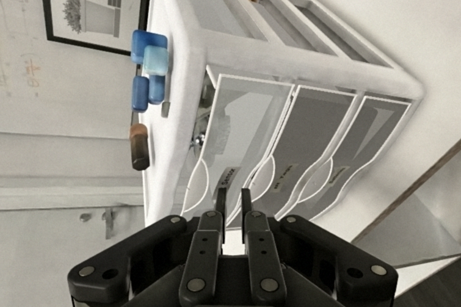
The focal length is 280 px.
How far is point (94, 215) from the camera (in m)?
1.302
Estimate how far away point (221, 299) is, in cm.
9.8
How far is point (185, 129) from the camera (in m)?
0.154
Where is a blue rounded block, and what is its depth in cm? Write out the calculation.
Position in the image: (149, 51)
Endpoints: (150, 32), (151, 104)
Apparent span = √((151 − 150)² + (104 − 32)²) = 72 px
Actual span ≈ 4.4 cm
Depth = focal length × actual span ÷ apparent span = 280 × 4.4 ÷ 72 = 17.1 cm
